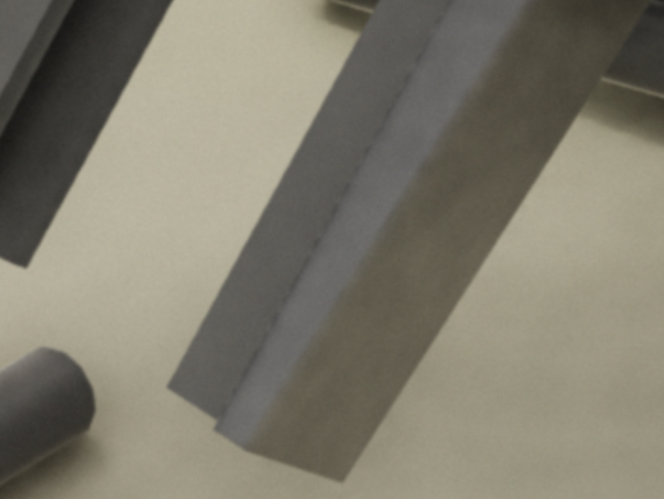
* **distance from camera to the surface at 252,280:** 0.518m.
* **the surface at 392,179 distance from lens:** 0.511m.
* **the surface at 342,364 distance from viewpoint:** 0.519m.
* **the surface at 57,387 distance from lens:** 0.575m.
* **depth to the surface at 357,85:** 0.517m.
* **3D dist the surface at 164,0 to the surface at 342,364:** 0.054m.
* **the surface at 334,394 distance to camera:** 0.521m.
